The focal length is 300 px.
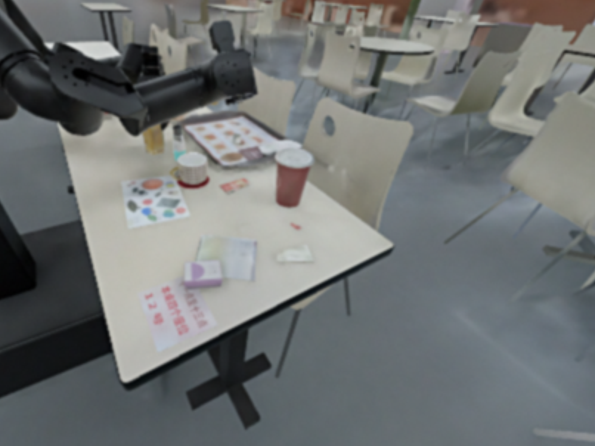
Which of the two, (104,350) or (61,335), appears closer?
(61,335)

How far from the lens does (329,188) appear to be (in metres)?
1.238

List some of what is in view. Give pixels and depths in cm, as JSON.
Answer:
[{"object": "dark gray serving tray", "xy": [200, 117], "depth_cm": 112.0}, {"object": "flat square packet", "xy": [234, 260], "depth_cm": 58.9}, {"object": "colourful printed sheet", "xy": [149, 208], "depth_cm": 67.7}, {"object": "red paper cup", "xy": [291, 179], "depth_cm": 71.3}, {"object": "notice", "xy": [183, 319], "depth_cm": 47.1}]

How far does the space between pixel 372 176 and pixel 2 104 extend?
1.063 meters

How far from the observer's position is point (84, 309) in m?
0.859

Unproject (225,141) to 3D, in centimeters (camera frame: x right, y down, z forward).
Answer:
(-25.4, -28.0, 101.3)

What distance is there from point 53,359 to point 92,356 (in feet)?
0.404

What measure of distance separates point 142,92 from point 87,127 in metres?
0.111

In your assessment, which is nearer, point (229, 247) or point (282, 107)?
point (229, 247)

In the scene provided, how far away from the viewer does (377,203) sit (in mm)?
1123

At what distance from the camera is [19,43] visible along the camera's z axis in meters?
0.373

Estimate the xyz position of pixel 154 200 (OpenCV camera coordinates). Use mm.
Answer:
(-364, -59, 707)

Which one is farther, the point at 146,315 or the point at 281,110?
the point at 281,110

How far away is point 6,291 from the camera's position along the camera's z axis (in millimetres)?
816

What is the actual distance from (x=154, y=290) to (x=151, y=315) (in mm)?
54

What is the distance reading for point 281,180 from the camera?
0.726 m

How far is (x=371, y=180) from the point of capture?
3.653ft

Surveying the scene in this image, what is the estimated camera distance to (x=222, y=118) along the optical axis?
117.6 centimetres
